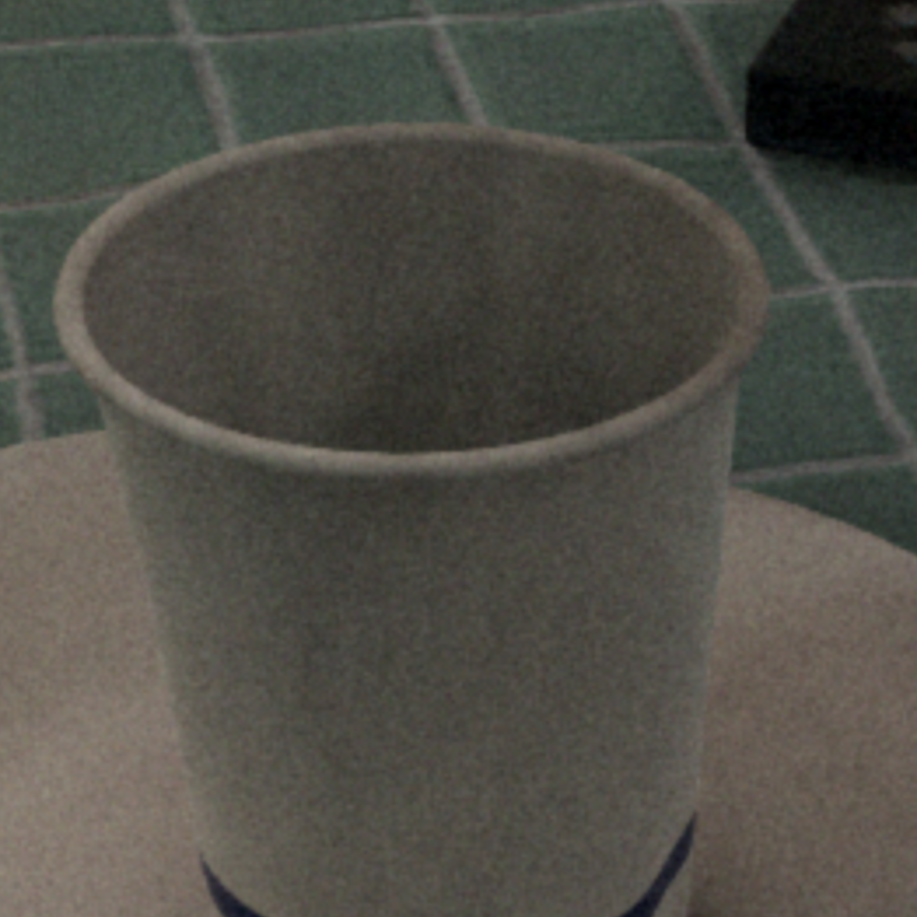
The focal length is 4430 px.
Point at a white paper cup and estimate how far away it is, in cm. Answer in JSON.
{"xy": [421, 607], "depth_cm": 42.6}
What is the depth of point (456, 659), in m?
0.431
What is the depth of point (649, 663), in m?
0.444
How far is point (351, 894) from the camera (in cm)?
45.1
